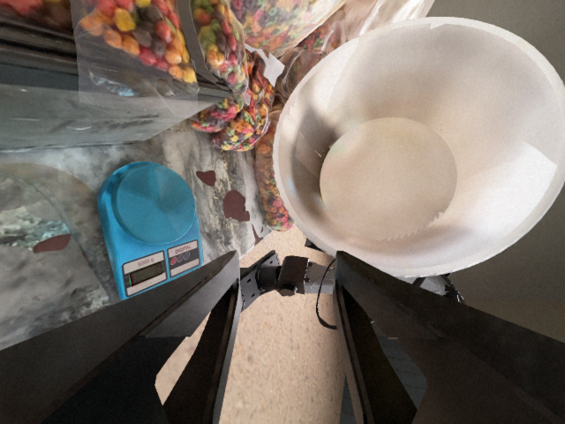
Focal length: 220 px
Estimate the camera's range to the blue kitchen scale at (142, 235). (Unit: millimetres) 326 mm
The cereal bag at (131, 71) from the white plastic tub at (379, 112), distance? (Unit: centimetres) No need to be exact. 18 cm
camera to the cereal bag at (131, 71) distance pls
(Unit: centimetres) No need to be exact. 17 cm
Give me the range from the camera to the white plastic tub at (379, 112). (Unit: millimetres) 151 mm
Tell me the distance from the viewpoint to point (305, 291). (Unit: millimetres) 521 mm
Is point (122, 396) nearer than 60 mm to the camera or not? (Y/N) Y
